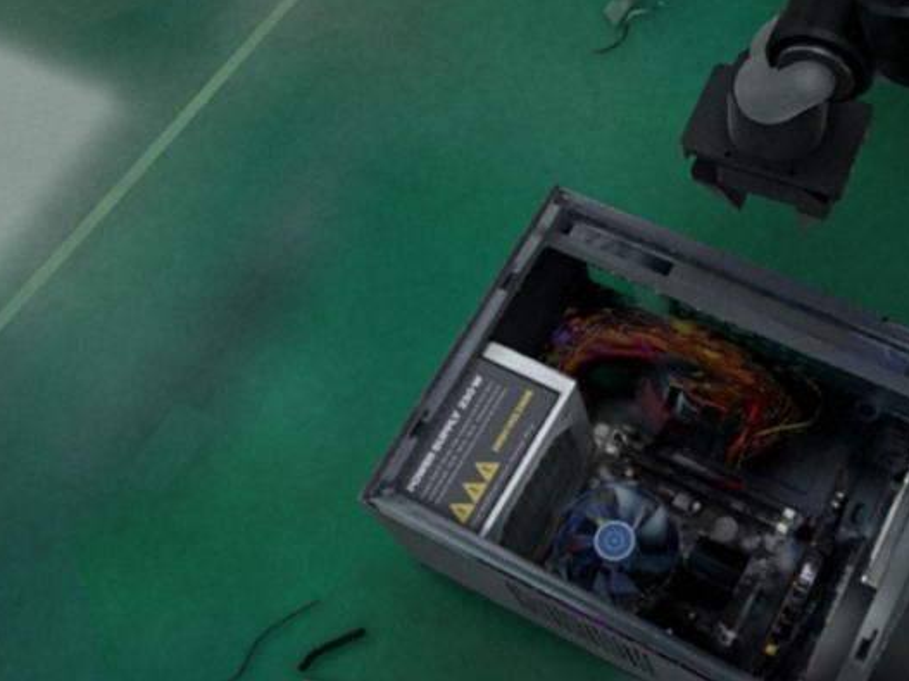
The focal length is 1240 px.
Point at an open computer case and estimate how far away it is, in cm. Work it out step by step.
Location: (756, 631)
Edge pixels: (584, 651), (756, 265)
Apparent size = sqrt((756 - 584)**2 + (651 - 265)**2) = 423 px
Actual size ~ 29.9 cm
Depth = focal length * actual size / apparent size = 1240 * 29.9 / 423 = 87.7 cm
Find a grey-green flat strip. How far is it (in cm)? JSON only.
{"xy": [613, 11], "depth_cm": 119.5}
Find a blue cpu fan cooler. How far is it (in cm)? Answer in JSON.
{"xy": [637, 552], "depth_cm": 89.3}
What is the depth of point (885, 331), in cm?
84.0
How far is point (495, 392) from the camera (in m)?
0.86
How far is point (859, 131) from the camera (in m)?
0.73
